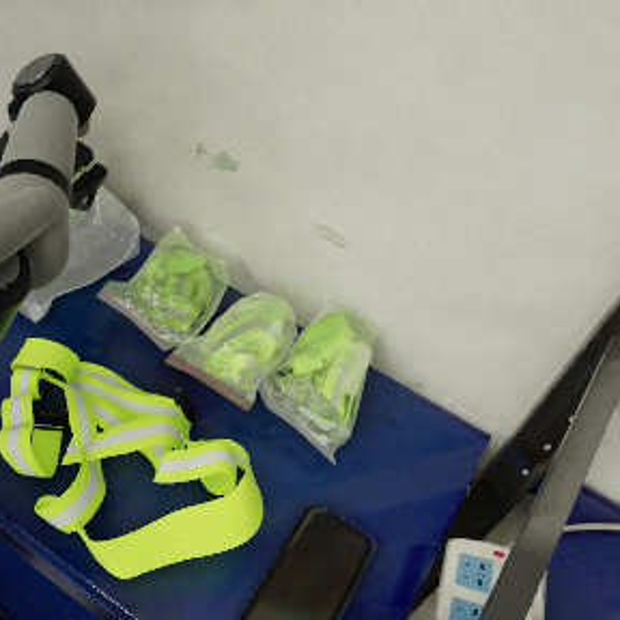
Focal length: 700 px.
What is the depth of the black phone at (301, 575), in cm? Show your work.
Physical span ≈ 7.9 cm
Opposite edges: (275, 559), (348, 603)
Apparent span = √((348 - 275)² + (603 - 559)²) = 85 px
Distance = focal length × physical span / apparent span = 700 × 7.9 / 85 = 65.1 cm
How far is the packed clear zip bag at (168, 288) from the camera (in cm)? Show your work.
Physical span ≈ 11.9 cm
Opposite edges: (138, 326), (199, 250)
Apparent span = √((199 - 138)² + (326 - 250)²) = 97 px
Distance = focal length × physical span / apparent span = 700 × 11.9 / 97 = 85.9 cm
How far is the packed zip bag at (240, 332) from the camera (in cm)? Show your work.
Physical span ≈ 13.2 cm
Opposite edges: (207, 385), (267, 292)
Apparent span = √((267 - 207)² + (385 - 292)²) = 111 px
Distance = focal length × physical span / apparent span = 700 × 13.2 / 111 = 83.2 cm
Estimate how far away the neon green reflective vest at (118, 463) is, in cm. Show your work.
Physical span ≈ 18.2 cm
Opposite edges: (63, 531), (179, 389)
Apparent span = √((179 - 63)² + (531 - 389)²) = 183 px
Distance = focal length × physical span / apparent span = 700 × 18.2 / 183 = 69.6 cm
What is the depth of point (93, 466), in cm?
72.2
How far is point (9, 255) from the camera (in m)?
0.474
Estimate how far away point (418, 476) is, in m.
0.767
